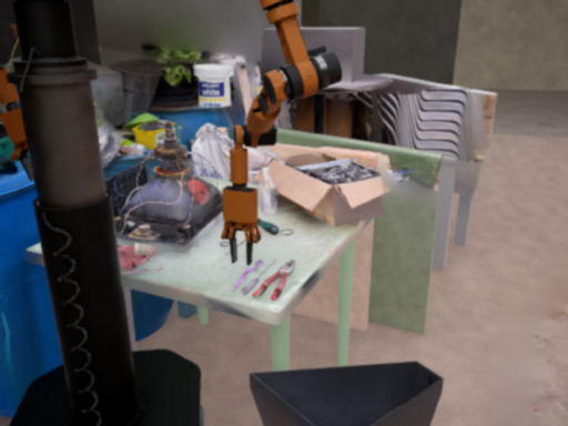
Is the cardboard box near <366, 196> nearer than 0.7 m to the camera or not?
no
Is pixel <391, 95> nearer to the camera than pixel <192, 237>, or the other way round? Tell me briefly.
It looks like pixel <192, 237> is nearer.
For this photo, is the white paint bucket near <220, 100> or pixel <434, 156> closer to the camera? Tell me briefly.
That would be pixel <434, 156>.
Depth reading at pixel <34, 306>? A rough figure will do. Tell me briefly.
1.7 m.
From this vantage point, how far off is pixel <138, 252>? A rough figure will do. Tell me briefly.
Pixel <138, 252> sits about 1.5 m away.
